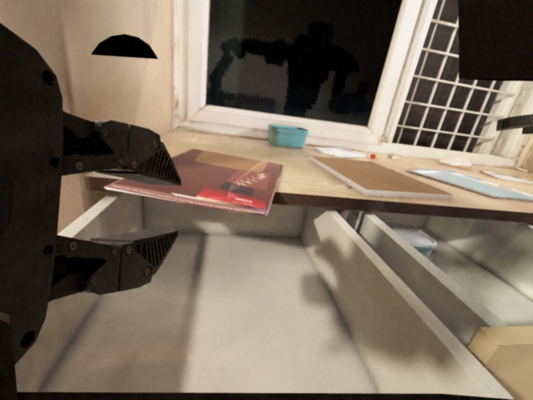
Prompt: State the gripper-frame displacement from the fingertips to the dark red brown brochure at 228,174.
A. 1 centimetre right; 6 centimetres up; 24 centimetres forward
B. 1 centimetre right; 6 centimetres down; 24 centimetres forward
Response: A. 1 centimetre right; 6 centimetres up; 24 centimetres forward

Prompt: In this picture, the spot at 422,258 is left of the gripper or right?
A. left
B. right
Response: B. right

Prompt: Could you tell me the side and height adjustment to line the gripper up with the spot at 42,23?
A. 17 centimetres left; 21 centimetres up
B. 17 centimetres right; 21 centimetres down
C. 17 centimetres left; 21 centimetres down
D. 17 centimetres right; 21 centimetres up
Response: A. 17 centimetres left; 21 centimetres up

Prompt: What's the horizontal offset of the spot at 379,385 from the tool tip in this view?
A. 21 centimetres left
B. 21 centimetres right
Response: B. 21 centimetres right

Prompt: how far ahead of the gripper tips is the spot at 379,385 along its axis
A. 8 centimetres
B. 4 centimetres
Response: A. 8 centimetres

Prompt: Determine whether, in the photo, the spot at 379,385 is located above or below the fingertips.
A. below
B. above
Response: A. below

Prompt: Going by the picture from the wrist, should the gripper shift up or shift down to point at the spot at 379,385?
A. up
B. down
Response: B. down

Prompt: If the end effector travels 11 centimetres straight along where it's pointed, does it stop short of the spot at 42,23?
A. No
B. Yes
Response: A. No

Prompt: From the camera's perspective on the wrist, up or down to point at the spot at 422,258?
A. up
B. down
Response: B. down

